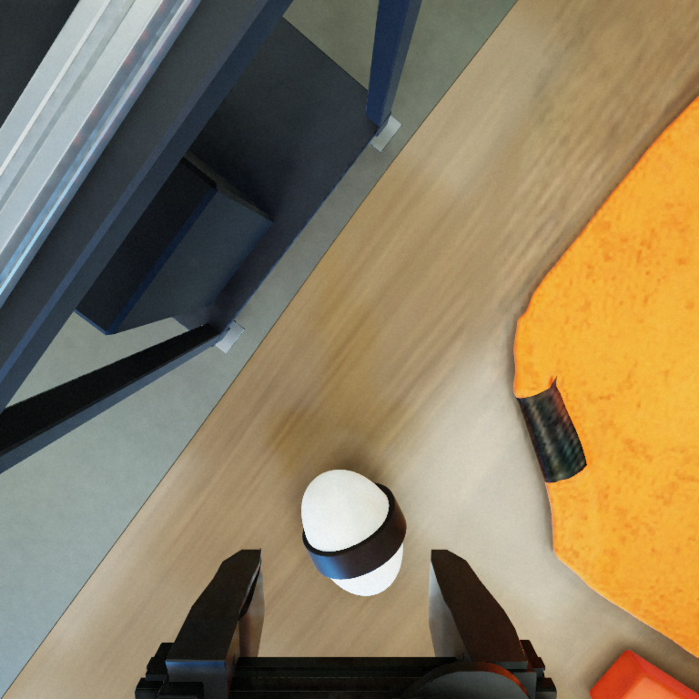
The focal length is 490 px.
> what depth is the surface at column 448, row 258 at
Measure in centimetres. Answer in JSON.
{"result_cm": 19.6}
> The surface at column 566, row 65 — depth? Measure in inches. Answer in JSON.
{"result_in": 7.2}
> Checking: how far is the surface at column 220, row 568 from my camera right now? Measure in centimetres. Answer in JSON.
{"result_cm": 14.9}
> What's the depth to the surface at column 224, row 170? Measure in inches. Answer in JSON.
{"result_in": 29.0}
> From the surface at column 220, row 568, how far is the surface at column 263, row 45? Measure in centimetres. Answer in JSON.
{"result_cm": 75.5}
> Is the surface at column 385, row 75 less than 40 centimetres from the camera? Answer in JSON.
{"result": false}
